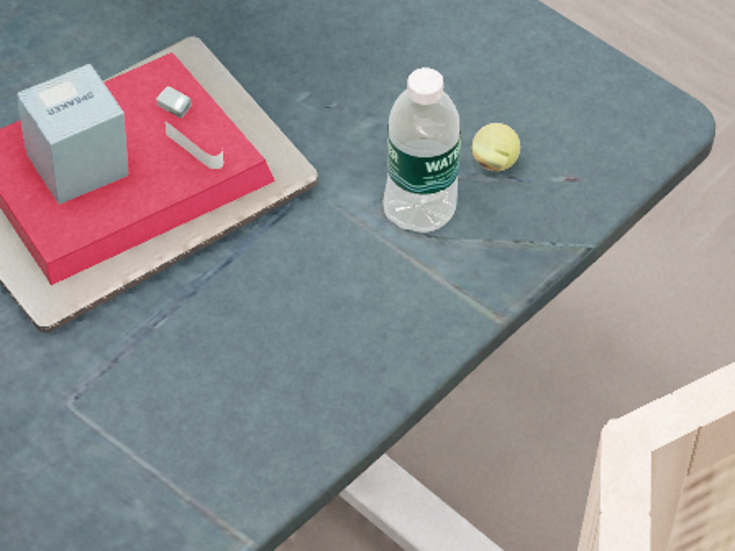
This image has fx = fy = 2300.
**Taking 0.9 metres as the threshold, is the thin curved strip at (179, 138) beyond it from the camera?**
yes

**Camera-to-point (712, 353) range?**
~2.9 metres

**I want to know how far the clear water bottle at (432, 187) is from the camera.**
~2.0 metres

